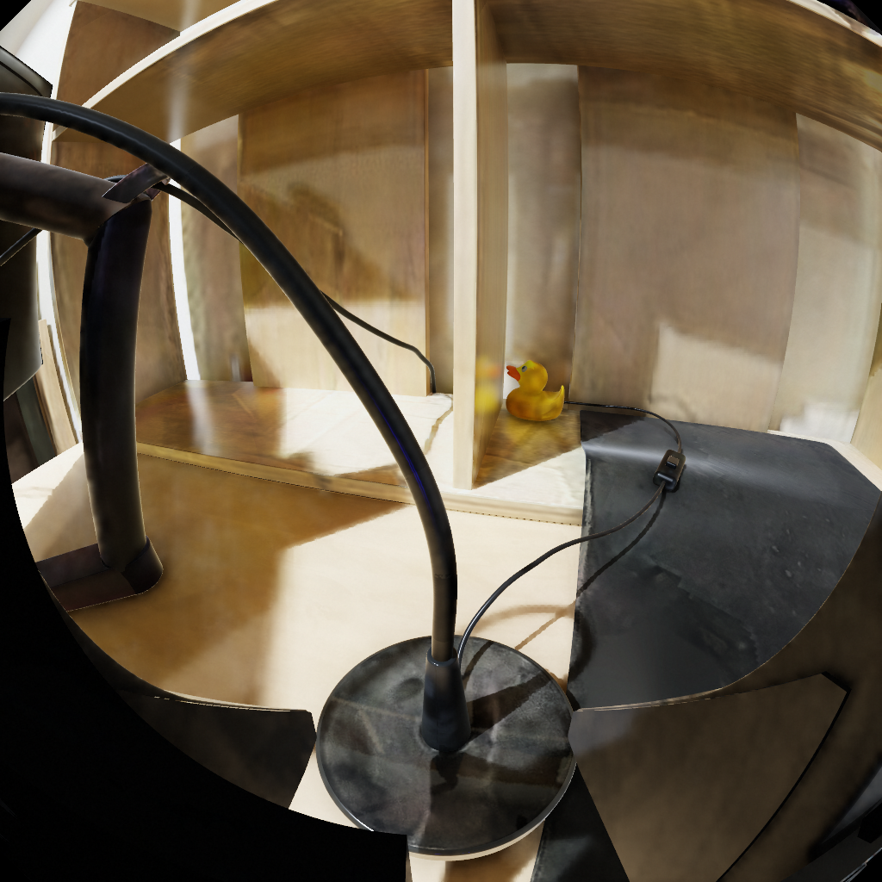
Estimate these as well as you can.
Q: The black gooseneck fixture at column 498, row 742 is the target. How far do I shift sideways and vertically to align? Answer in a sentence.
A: Shift 2.4 centimetres to the right and 5.3 centimetres down.
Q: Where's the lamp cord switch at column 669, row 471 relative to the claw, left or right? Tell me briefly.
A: Going by the photo, right.
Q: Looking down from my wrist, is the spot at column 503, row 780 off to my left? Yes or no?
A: No
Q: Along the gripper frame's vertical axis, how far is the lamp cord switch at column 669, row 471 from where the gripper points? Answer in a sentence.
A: The gripper's vertical error to the lamp cord switch at column 669, row 471, expressed in its own frame, is 3.5 centimetres up.
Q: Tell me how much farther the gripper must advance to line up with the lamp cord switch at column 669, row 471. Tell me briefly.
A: Around 21.6 centimetres forward.
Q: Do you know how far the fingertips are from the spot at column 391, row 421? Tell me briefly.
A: About 8.7 centimetres straight-line.
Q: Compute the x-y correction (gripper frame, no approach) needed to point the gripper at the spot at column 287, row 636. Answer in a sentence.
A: Aligning the claw with the spot at column 287, row 636 in the gripper's own frame takes 9.5 centimetres to the left and 5.1 centimetres down.
